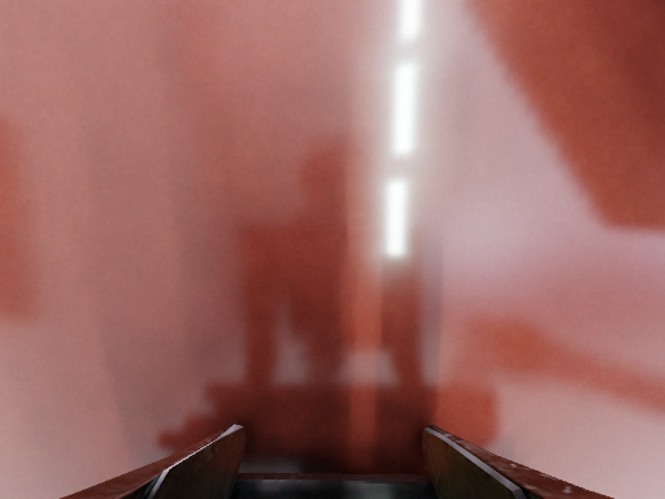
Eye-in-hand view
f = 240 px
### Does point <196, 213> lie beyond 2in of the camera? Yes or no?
yes

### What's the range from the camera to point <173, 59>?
approximately 3.1in

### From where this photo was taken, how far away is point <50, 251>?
approximately 3.6in

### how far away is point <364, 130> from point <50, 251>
approximately 5.1in

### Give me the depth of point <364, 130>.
approximately 3.3in

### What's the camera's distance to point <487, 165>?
approximately 3.4in

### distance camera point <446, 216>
approximately 3.5in

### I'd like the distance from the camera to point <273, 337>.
approximately 3.9in

